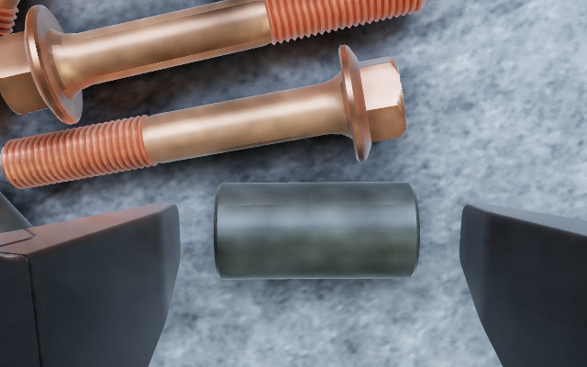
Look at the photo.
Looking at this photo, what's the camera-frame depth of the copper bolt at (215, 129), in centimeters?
10.8
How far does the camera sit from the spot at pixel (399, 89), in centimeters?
10.2
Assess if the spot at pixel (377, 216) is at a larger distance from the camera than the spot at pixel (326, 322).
nope
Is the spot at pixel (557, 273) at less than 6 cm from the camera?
nope
